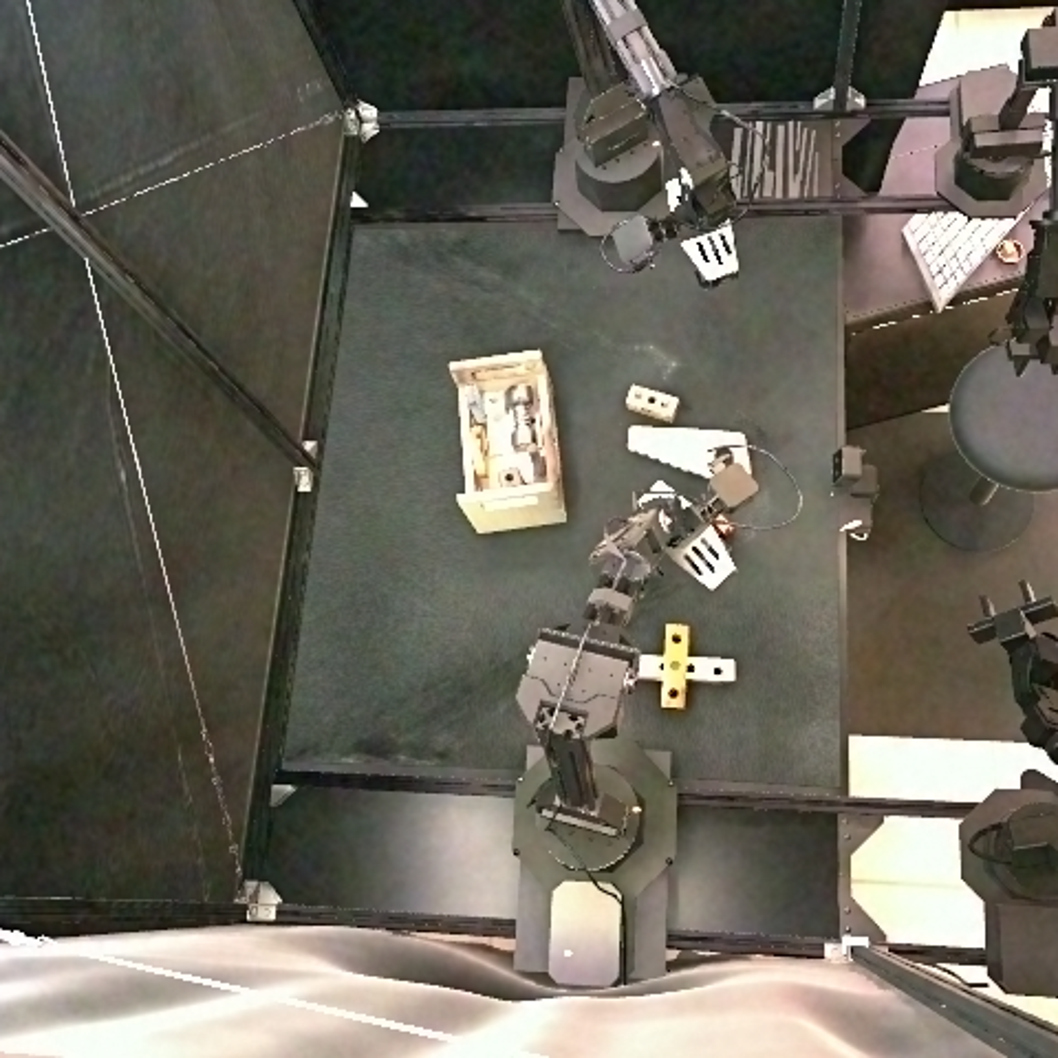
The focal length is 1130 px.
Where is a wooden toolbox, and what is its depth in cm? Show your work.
Pixel: (490, 503)
Edges: (496, 357), (514, 528)
Apparent size = √((514 − 496)² + (528 − 357)²) = 172 px
Physical size ≈ 23.4 cm
Distance from the camera = focal length × physical size / apparent size = 1130 × 23.4 / 172 = 153.7 cm
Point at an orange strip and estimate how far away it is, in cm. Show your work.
Pixel: (675, 653)
Edges: (672, 707), (677, 623)
Apparent size = √((677 − 672)² + (707 − 623)²) = 84 px
Physical size ≈ 10.9 cm
Distance from the camera = focal length × physical size / apparent size = 1130 × 10.9 / 84 = 146.6 cm
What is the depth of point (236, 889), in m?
1.45
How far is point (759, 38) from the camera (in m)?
1.63
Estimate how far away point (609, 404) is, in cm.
161.6
